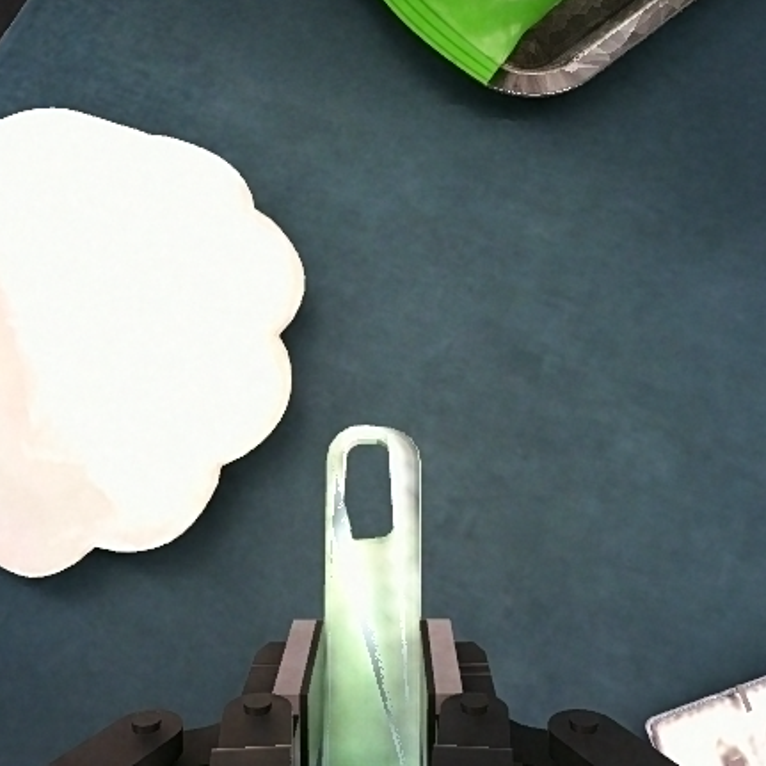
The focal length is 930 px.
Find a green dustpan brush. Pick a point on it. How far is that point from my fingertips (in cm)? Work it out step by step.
Where the fingertips would meet: pixel (371, 675), depth ≈ 20.2 cm
Green dustpan brush: pixel (367, 638), depth ≈ 20.4 cm
Ahead = object depth − fingertip depth = 20.4 − 20.2 = 0.2 cm
Right of the fingertips ≈ -0.1 cm
Down from the fingertips ≈ -0.7 cm
Total distance = √(ahead² + right² + down²) = √(0.2² + (-0.1)² + (-0.7)²) = 0.7 cm
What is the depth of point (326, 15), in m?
0.399
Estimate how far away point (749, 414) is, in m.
0.341
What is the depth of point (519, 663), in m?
0.314
